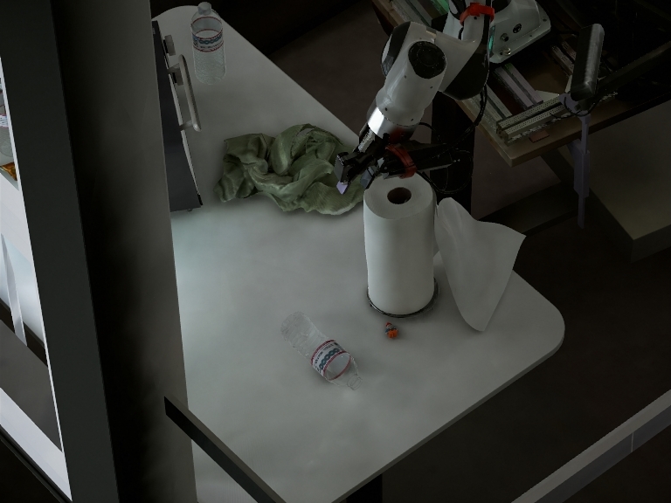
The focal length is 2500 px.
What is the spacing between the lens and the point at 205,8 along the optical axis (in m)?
4.99

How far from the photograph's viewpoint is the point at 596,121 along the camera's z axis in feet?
16.47

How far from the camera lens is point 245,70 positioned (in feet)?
16.88

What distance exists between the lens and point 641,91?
5071 mm

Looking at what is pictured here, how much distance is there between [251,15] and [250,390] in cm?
163.2

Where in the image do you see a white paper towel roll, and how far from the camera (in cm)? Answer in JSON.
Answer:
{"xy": [396, 240], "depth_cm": 453.7}

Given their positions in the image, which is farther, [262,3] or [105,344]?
[262,3]

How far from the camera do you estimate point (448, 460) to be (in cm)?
540.7

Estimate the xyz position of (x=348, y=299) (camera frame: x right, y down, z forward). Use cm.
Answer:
(2.4, 9.0, 474.2)

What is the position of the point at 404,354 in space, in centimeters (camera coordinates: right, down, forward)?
(12.9, 19.3, 465.2)

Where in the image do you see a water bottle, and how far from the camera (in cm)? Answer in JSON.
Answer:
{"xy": [335, 356], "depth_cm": 457.1}

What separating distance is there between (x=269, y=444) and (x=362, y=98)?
69.93 inches

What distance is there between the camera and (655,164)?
5615 millimetres

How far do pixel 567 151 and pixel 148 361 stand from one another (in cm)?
193.1

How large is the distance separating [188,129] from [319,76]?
1189mm

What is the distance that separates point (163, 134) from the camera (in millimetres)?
4747

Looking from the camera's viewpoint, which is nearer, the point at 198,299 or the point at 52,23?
the point at 52,23

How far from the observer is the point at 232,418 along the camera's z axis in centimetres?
456.1
